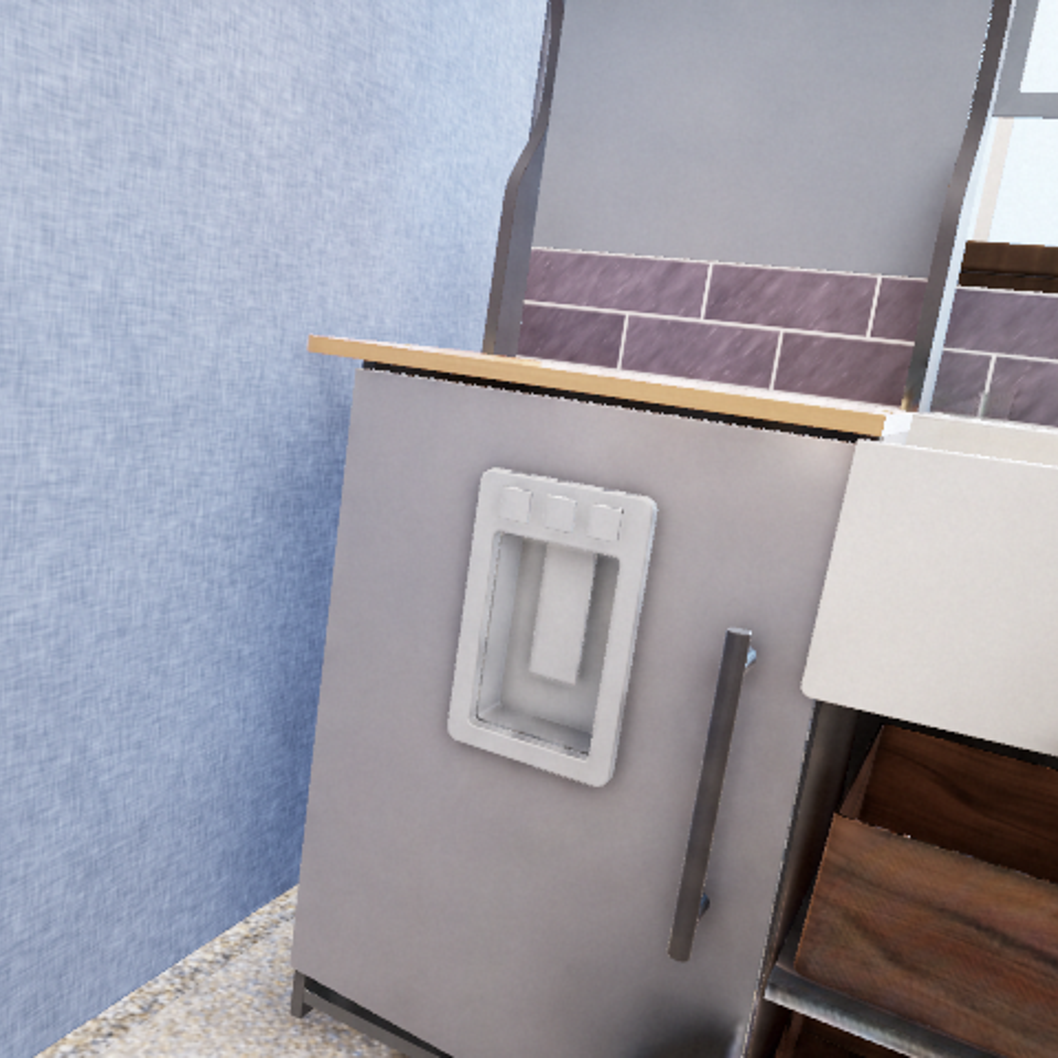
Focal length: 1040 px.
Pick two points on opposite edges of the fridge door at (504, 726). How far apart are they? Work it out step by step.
Actual span ~ 33.6 cm
Edges: (320, 698), (799, 772)
Span in the image = sqrt((799 - 320)**2 + (772 - 698)**2) = 485 px
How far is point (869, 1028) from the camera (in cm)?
60.5
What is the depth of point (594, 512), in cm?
63.3
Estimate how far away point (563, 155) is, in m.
0.88
